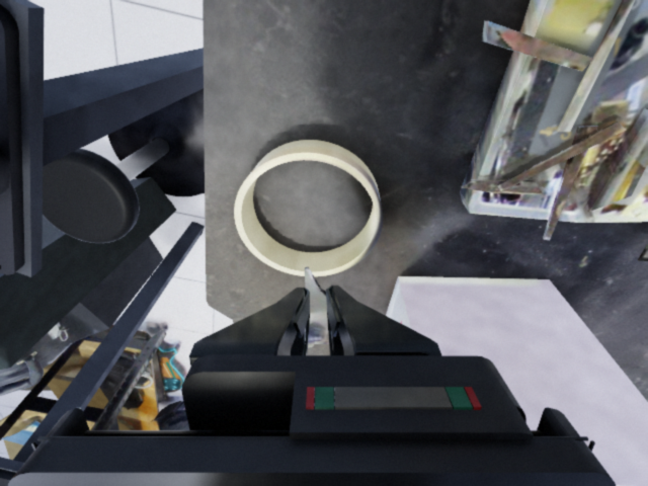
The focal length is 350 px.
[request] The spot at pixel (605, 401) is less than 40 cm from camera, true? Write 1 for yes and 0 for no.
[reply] 1
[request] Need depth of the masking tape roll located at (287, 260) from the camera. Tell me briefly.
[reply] 25.8 cm or so.
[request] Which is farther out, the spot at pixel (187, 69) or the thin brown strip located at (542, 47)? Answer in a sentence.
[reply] The spot at pixel (187, 69) is the farther one.
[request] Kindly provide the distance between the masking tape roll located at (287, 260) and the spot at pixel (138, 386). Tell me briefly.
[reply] Straight line: 150.7 cm.
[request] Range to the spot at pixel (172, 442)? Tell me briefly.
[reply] Maybe 6.1 cm.
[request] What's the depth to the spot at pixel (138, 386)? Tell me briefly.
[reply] Close to 143.8 cm.
